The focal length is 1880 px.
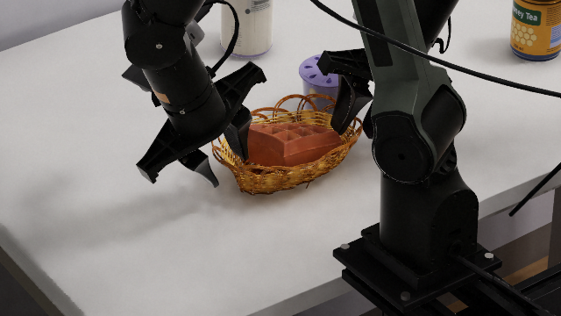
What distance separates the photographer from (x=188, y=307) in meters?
1.86

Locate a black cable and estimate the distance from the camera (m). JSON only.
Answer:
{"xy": [517, 294], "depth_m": 1.770}

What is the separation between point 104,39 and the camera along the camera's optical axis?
2297 mm

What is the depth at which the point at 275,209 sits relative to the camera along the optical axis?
1998mm

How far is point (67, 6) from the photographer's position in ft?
7.56

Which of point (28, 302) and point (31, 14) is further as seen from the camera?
point (28, 302)

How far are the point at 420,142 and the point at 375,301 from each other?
19.9 centimetres

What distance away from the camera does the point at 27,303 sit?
2484mm

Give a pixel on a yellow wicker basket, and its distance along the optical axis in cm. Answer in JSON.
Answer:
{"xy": [244, 178], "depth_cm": 199.9}

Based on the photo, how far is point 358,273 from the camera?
181.3cm

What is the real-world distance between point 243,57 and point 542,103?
36.1 centimetres

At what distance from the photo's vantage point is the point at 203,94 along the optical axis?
6.161 feet

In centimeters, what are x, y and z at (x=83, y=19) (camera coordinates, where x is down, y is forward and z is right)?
(-17.1, 233.0, -24.4)

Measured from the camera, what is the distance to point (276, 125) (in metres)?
2.05

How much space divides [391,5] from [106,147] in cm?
52.9

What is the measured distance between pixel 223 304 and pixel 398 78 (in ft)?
1.02

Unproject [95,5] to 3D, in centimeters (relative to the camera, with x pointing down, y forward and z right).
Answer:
(-18.9, 233.2, -23.0)

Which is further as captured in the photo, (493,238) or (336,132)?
(493,238)

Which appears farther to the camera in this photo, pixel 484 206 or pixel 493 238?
pixel 493 238
